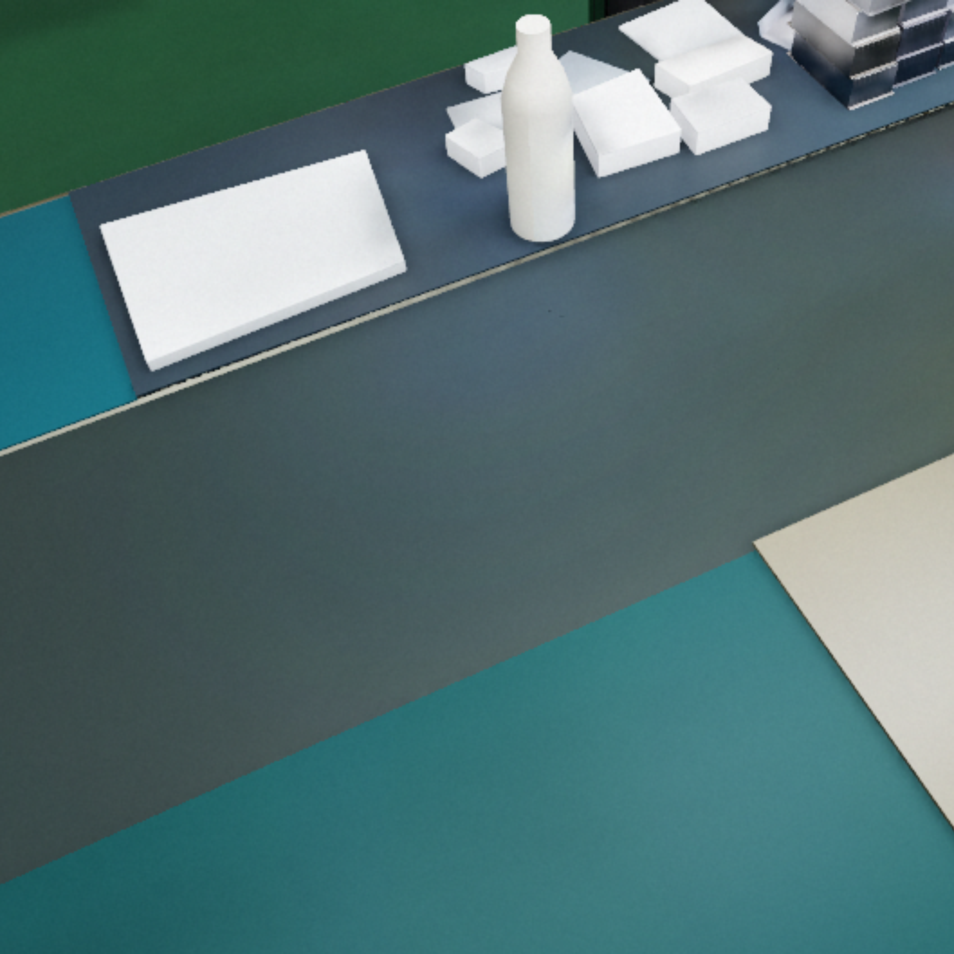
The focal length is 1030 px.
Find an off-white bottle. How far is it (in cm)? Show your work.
Location: (549, 127)
Opposite edges: (535, 14), (538, 241)
Apparent size = sqrt((538 - 535)^2 + (241 - 14)^2) = 227 px
Actual size ≈ 18.9 cm
Depth = focal length * actual size / apparent size = 1030 * 18.9 / 227 = 85.8 cm
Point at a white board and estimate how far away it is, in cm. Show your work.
Location: (294, 256)
Opposite edges: (124, 298), (385, 209)
Apparent size = sqrt((385 - 124)^2 + (298 - 209)^2) = 276 px
Actual size ≈ 24.4 cm
Depth = focal length * actual size / apparent size = 1030 * 24.4 / 276 = 91.1 cm
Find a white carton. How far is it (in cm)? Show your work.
Location: (606, 118)
Opposite edges: (581, 142), (665, 107)
Apparent size = sqrt((665 - 581)^2 + (142 - 107)^2) = 91 px
Actual size ≈ 8.6 cm
Depth = focal length * actual size / apparent size = 1030 * 8.6 / 91 = 97.3 cm
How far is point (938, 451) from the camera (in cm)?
78.2
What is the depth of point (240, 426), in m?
0.838
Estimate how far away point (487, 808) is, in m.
0.643
